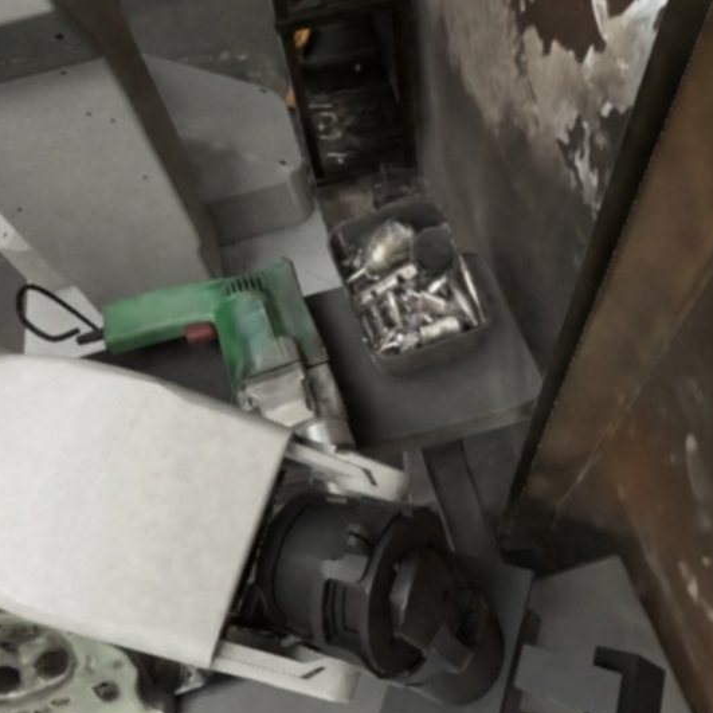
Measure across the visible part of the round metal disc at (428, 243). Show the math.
Actual size ≈ 4.1 cm
Edges: (418, 233), (449, 264)
Size in pixels = √((449 - 418)² + (264 - 233)²) = 44 px
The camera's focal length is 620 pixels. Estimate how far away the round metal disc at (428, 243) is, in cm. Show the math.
Depth = focal length · actual size / size in pixels = 620 · 4.1 / 44 = 57.8 cm
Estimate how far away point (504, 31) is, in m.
0.646
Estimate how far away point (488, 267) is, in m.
0.616
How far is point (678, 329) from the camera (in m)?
0.373
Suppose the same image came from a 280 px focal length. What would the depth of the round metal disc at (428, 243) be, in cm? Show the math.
Depth = focal length · actual size / size in pixels = 280 · 4.1 / 44 = 26.1 cm
